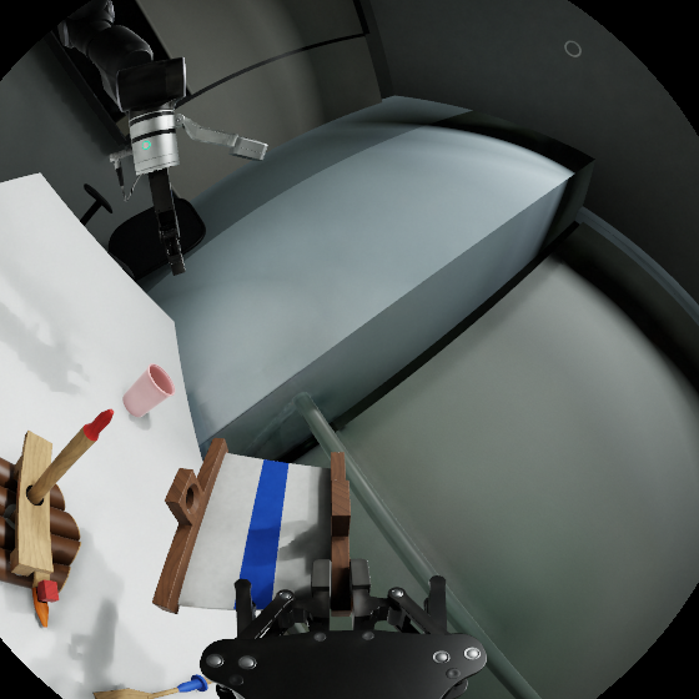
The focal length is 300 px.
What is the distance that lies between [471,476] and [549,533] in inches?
14.74

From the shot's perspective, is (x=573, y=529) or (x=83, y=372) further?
(x=573, y=529)

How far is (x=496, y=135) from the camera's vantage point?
121.4 centimetres

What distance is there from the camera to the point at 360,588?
9.6cm

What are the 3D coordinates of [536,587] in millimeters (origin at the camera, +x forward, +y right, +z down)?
(625, 643, 775)

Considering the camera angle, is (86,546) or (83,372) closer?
(86,546)

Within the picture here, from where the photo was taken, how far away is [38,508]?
4.13 inches

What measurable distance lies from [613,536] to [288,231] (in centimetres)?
170.2

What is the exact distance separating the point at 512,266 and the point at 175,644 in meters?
1.52

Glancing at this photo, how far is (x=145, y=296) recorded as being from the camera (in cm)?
77.9

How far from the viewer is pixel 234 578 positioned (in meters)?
0.11

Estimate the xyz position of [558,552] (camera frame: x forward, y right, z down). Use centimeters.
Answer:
(66.3, 72.5, 66.9)

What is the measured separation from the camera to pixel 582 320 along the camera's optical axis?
3.394ft

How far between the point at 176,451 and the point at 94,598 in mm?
356

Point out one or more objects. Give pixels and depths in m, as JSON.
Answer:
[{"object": "wooden bracket", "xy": [38, 454], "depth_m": 0.133}, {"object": "mast", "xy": [34, 494], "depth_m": 0.104}, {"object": "pink cup", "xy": [140, 395], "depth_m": 0.404}]

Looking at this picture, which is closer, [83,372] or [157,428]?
[83,372]

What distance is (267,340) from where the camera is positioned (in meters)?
0.84

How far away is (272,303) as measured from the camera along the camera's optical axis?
0.91 metres
